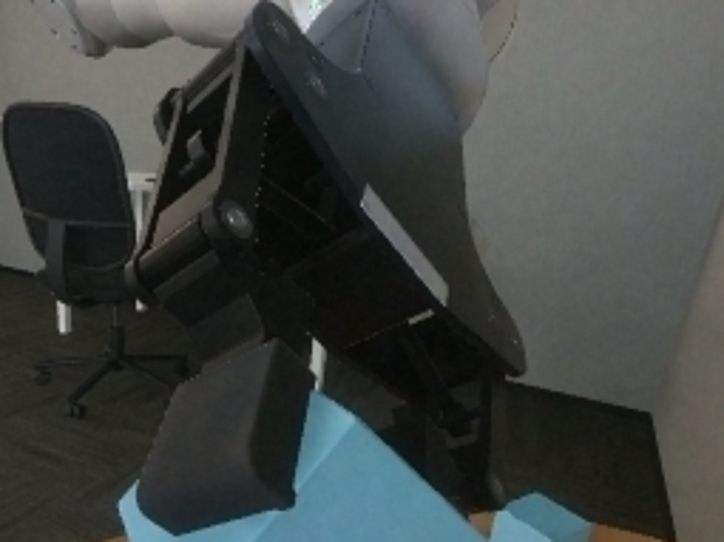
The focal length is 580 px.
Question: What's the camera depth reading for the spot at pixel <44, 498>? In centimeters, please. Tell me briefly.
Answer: The spot at pixel <44, 498> sits about 141.1 cm away.

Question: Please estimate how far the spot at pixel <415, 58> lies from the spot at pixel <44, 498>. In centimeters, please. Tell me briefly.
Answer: Close to 166.1 cm.

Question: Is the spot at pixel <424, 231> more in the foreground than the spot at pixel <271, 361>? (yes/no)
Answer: No.

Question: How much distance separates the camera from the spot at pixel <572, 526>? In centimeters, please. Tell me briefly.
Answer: Roughly 27.2 cm.

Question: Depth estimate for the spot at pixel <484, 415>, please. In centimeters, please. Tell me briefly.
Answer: Somewhere near 11.3 cm.

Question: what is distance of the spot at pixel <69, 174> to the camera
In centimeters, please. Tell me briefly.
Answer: Close to 173.8 cm.

